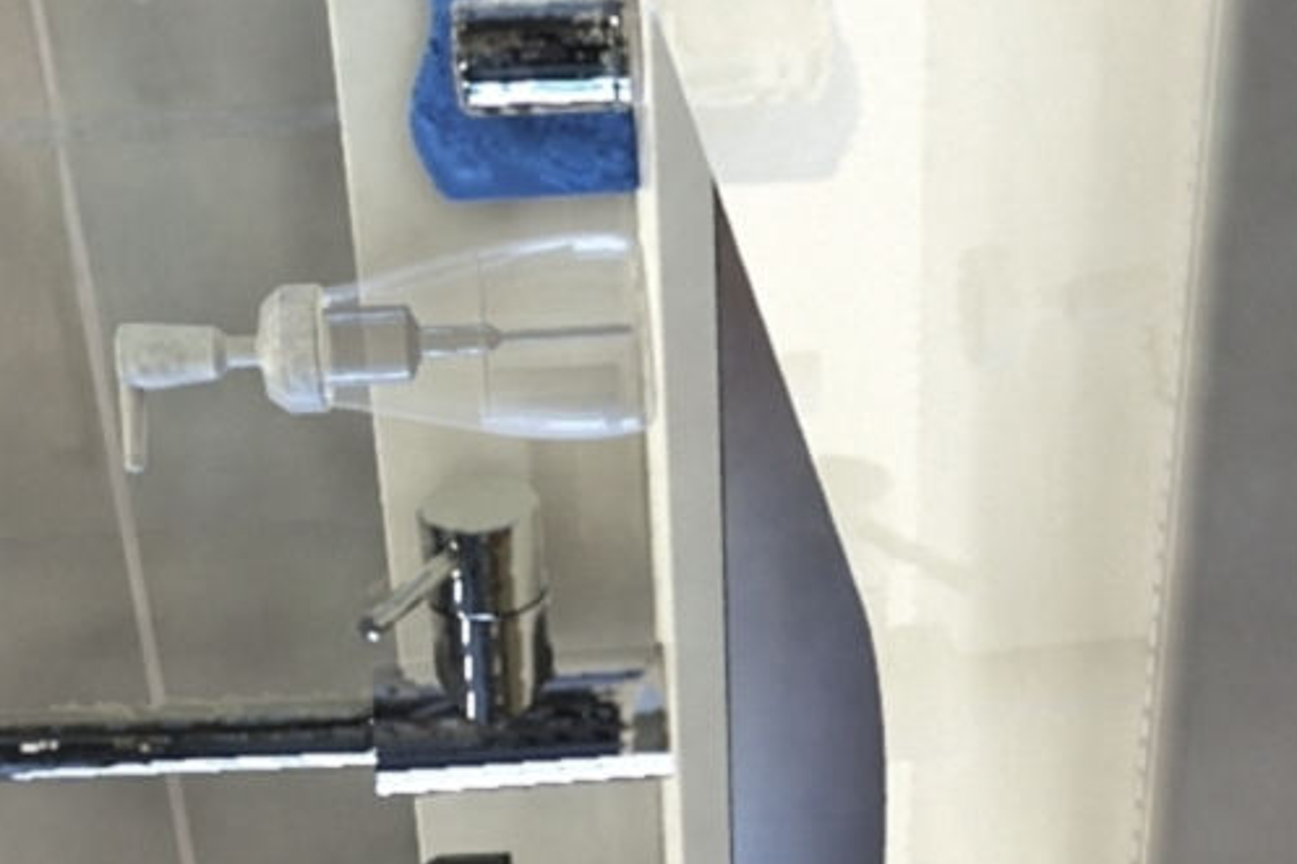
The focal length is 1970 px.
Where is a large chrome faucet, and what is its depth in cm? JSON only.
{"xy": [131, 745], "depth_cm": 73.2}
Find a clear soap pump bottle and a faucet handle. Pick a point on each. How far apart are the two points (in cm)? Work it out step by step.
Clear soap pump bottle: pixel (541, 366), depth ~ 66.4 cm
Faucet handle: pixel (499, 578), depth ~ 70.7 cm
Difference across the image ~ 7.5 cm
Depth difference = 70.7 - 66.4 = 4.3 cm
Straight-line distance = sqrt(difference across the image**2 + depth difference**2) = sqrt(7.5**2 + 4.3**2) = 8.6 cm
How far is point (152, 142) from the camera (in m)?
0.711
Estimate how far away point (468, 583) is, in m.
0.706
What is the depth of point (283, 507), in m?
0.779
